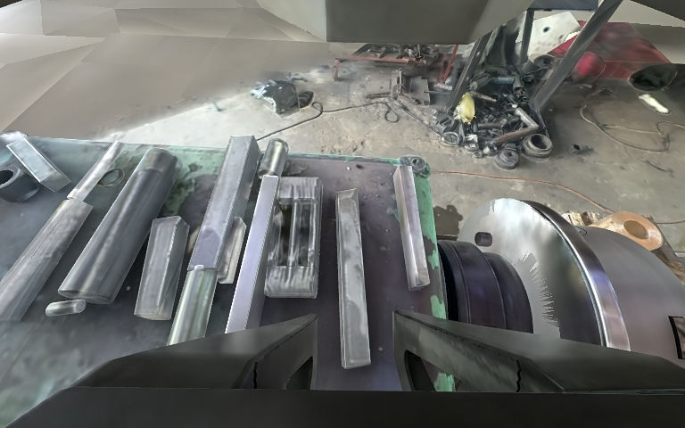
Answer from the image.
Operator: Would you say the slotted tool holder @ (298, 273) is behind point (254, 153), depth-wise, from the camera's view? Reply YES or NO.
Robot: NO.
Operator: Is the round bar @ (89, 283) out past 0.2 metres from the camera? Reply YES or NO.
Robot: NO.
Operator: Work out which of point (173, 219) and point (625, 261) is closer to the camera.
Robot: point (173, 219)
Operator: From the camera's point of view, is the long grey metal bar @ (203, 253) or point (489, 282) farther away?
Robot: point (489, 282)
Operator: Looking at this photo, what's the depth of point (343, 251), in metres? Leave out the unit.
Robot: 0.130
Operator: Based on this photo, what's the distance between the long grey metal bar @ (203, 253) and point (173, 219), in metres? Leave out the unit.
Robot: 0.033
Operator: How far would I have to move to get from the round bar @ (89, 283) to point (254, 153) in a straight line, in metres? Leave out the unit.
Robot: 0.106
